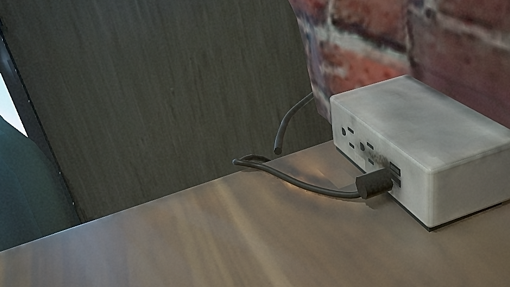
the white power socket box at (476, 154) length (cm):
15.0
